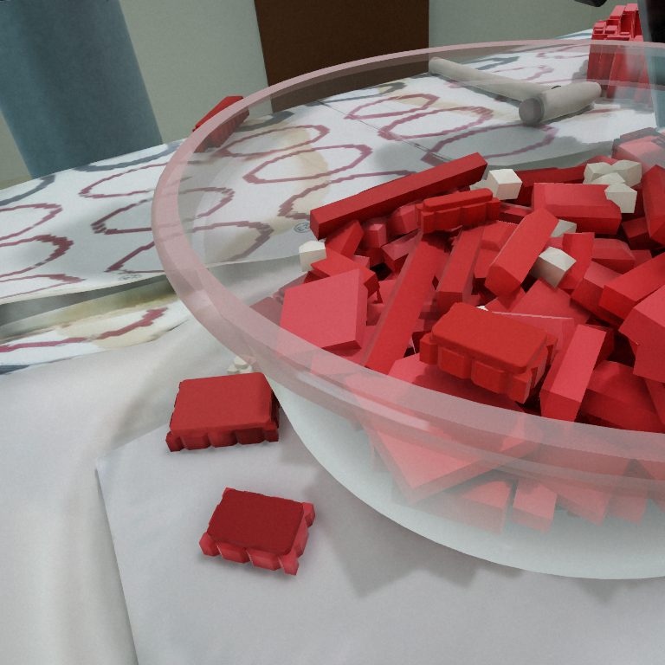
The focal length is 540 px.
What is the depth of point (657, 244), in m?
0.162
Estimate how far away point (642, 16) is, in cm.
26.2
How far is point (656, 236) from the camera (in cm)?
15.5
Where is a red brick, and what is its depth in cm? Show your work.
Location: (224, 416)
Opposite edges: (171, 416), (279, 405)
Span in pixels = √((279 − 171)² + (416 − 405)²) = 109 px
Physical span ≈ 3.2 cm
Depth = focal length × physical span / span in pixels = 540 × 3.2 / 109 = 15.9 cm
